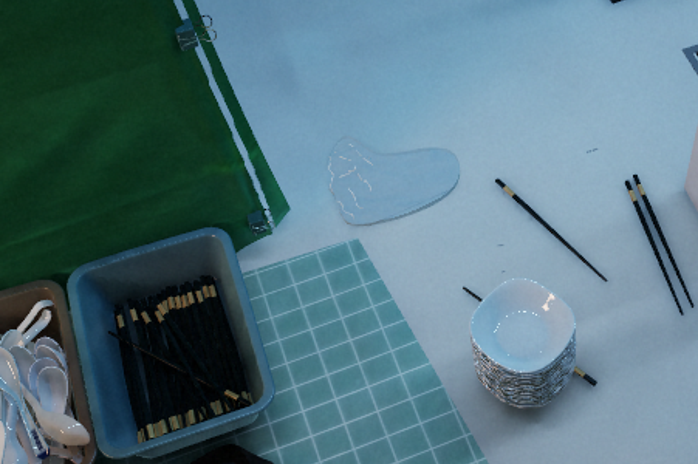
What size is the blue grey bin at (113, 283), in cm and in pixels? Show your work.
Actual size ≈ 29.0 cm
Edge pixels: (137, 247), (194, 443)
Size in pixels = √((194 - 137)² + (443 - 247)²) = 204 px
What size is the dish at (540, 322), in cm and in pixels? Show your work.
Actual size ≈ 12.7 cm
Edge pixels: (489, 293), (555, 359)
Size in pixels = √((555 - 489)² + (359 - 293)²) = 93 px
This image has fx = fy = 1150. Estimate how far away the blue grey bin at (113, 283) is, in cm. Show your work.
Distance = focal length · actual size / size in pixels = 1150 · 29.0 / 204 = 163.5 cm
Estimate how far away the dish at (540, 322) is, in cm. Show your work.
Distance = focal length · actual size / size in pixels = 1150 · 12.7 / 93 = 157.0 cm
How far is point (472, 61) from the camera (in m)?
1.94
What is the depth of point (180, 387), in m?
1.58
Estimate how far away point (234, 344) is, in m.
1.62
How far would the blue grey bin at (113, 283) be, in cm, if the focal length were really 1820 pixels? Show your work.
Distance = focal length · actual size / size in pixels = 1820 · 29.0 / 204 = 258.7 cm
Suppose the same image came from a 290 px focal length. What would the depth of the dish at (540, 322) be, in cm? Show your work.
Distance = focal length · actual size / size in pixels = 290 · 12.7 / 93 = 39.6 cm
